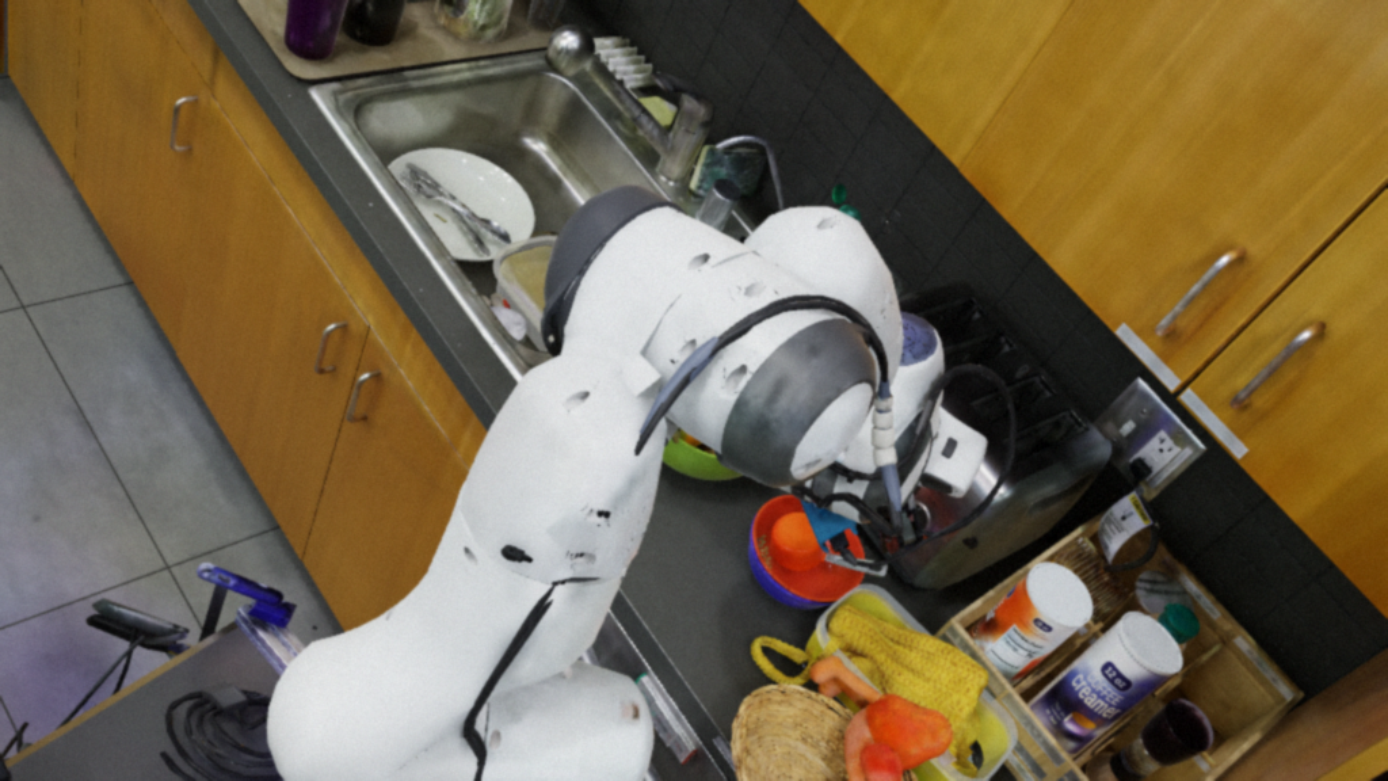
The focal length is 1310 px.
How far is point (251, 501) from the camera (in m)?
2.303
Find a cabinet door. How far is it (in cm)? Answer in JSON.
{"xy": [288, 412], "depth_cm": 201.0}
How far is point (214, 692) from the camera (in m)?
1.163
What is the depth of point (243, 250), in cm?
196.4
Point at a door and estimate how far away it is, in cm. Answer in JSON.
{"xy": [118, 73], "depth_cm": 214.2}
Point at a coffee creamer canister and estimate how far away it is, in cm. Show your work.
Pixel: (1144, 659)
Edges: (1084, 652), (1131, 709)
Size in the image = sqrt((1131 - 1084)^2 + (709 - 652)^2) = 74 px
True size: about 7.5 cm
Depth = focal length * true size / size in the image = 1310 * 7.5 / 74 = 132.8 cm
